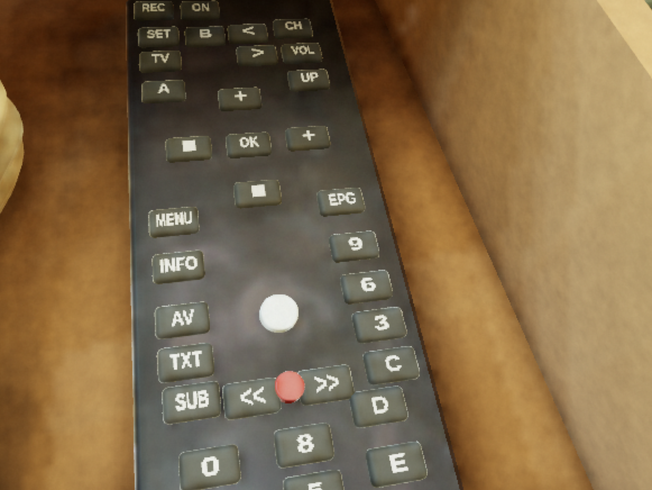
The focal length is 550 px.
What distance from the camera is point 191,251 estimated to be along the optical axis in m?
0.107

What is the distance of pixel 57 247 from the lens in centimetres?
13.2

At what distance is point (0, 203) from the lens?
0.383 feet

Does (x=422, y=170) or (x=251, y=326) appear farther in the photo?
(x=422, y=170)

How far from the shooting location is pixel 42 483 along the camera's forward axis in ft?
0.372

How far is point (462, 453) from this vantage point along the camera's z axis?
12.0 centimetres

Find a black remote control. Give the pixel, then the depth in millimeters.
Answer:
(348, 424), 97 millimeters

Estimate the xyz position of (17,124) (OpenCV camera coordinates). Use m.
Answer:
(-0.064, -0.025, 0.115)

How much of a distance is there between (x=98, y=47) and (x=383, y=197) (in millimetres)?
99

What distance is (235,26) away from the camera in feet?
0.426

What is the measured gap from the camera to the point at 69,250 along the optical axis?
0.132 meters

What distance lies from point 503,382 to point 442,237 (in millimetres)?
37

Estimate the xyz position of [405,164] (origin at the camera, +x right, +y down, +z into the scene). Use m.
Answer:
(0.022, -0.022, 0.148)

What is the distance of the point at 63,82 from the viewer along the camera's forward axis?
0.151m

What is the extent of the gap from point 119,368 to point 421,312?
0.068m

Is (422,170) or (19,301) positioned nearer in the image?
(19,301)

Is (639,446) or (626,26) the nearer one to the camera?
(626,26)

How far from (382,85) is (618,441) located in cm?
10.5
